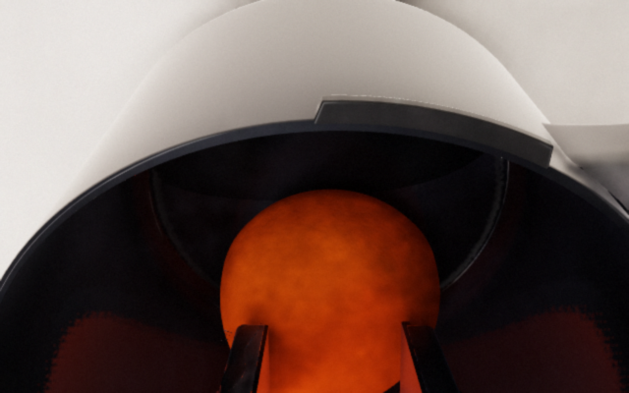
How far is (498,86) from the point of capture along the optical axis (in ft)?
0.354

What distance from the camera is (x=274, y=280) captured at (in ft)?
0.480

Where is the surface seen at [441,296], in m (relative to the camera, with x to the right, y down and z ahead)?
(0.037, 0.029, 0.189)

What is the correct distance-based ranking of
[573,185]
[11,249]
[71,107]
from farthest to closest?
[11,249] → [71,107] → [573,185]

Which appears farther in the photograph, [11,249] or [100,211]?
[11,249]

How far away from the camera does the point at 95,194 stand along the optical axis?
8.1cm

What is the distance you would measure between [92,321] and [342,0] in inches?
3.48

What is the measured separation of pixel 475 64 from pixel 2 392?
0.098 meters

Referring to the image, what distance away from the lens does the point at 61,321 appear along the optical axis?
130mm

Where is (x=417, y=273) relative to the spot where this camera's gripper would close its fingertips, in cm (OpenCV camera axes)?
(2.0, -2.0, 0.3)

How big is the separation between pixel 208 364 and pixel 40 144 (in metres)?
0.073

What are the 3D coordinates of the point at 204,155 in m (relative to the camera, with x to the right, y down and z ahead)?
(-0.029, -0.011, 0.169)

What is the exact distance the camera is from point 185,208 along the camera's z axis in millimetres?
177

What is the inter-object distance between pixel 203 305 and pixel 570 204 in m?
0.104

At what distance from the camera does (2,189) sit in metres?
0.175

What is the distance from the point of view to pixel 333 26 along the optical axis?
11.5cm

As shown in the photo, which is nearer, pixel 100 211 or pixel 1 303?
pixel 1 303

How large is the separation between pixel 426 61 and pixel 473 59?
19 mm

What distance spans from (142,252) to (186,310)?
0.021 metres

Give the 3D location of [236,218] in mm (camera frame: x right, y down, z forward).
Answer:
(-22, 6, 178)

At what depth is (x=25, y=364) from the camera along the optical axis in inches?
4.50

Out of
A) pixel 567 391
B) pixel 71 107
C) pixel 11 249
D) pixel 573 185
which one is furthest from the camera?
pixel 11 249

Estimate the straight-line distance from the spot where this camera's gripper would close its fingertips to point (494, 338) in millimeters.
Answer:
46

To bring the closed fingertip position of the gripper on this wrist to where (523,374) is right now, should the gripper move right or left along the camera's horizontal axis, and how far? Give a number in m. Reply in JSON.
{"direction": "right", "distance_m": 0.045}

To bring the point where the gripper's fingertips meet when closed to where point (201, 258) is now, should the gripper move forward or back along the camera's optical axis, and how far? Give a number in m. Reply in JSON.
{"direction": "forward", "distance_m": 0.035}

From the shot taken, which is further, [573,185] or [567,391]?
[567,391]

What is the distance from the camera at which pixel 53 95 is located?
0.529 ft
